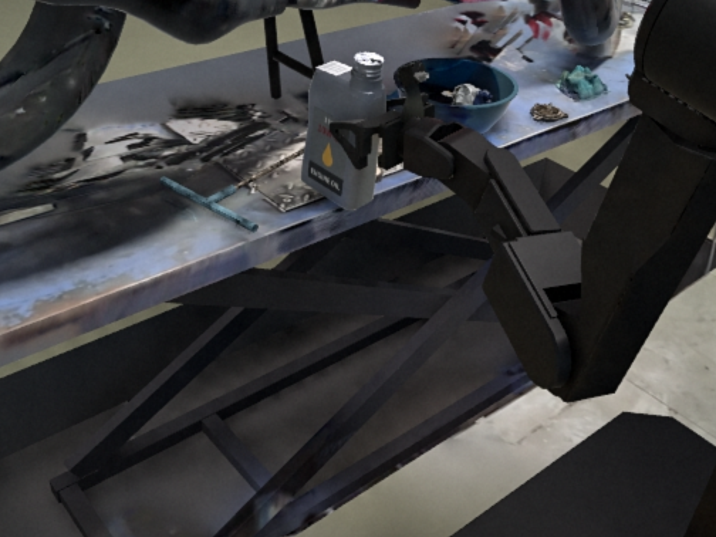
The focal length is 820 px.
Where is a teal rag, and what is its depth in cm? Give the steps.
Location: (581, 88)
Endpoints: (562, 72), (602, 92)
Size in the image = √((602 - 562)² + (92 - 72)²) = 45 px
True size ≈ 8.9 cm
Depth = focal length · true size / size in the image = 820 · 8.9 / 45 = 162.2 cm
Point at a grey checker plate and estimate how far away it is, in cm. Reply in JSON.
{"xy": [287, 191], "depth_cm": 124.6}
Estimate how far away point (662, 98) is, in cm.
65.7
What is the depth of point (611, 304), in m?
0.760
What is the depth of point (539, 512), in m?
1.262
